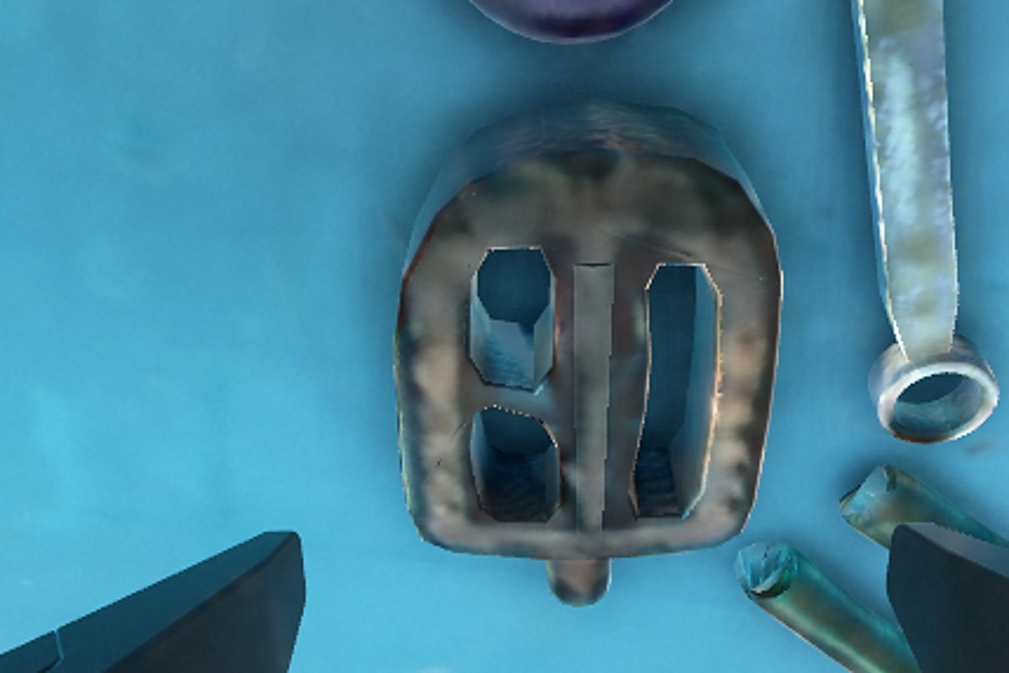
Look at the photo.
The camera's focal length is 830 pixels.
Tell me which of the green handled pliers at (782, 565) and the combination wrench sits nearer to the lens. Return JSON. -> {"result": "combination wrench"}
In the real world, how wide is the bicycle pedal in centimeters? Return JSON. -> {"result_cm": 6.1}
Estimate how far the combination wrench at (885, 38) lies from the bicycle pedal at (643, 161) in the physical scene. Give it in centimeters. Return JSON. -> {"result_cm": 3.8}
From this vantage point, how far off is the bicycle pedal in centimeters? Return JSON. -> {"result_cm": 11.1}
